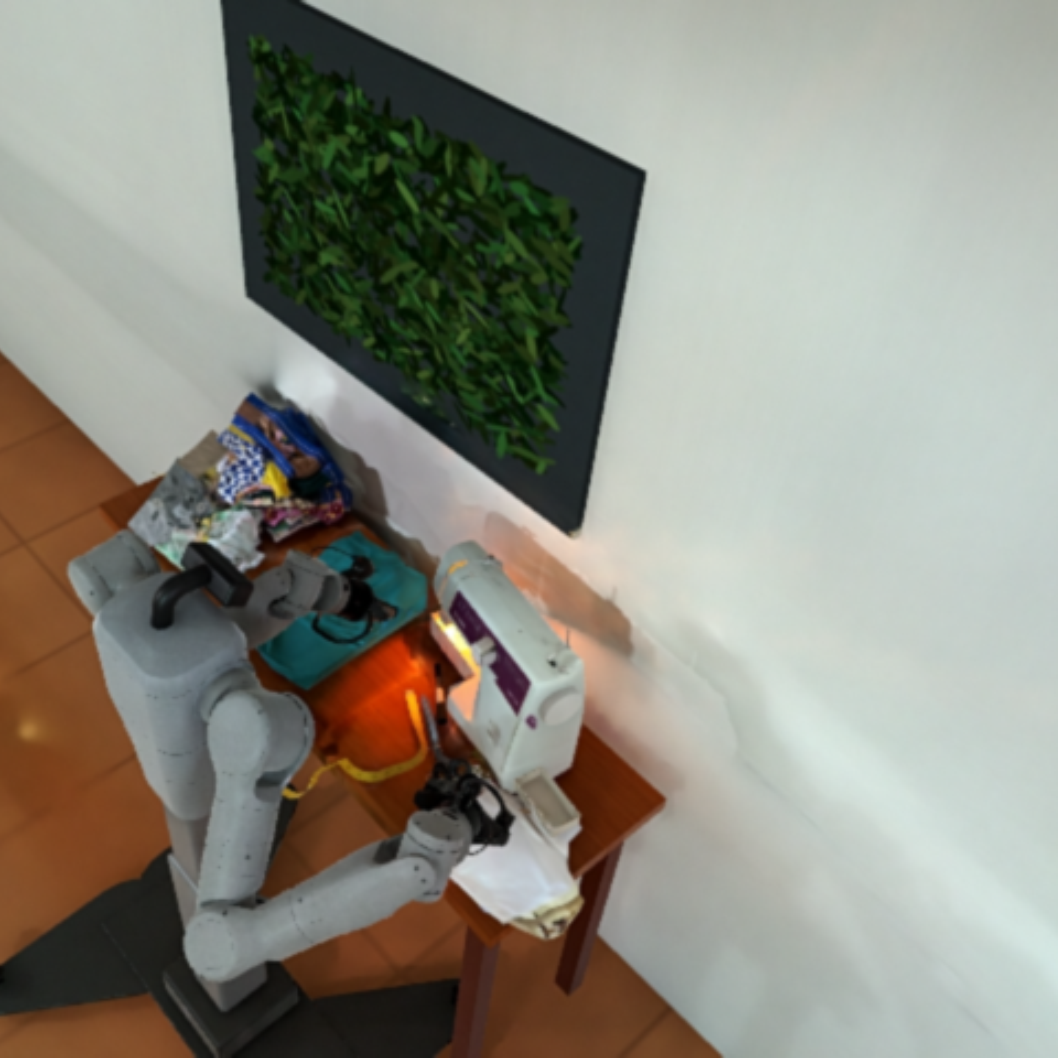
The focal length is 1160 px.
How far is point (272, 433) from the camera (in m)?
2.566
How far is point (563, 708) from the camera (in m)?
1.905
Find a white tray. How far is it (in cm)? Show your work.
Location: (536, 785)
Edge pixels: (525, 773), (567, 828)
Span in pixels = sqrt((567 - 525)^2 + (828 - 773)^2) = 69 px
Real span: about 12.3 cm
Distance = focal length * real span / span in pixels = 1160 * 12.3 / 69 = 206.8 cm
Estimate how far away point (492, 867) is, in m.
1.905
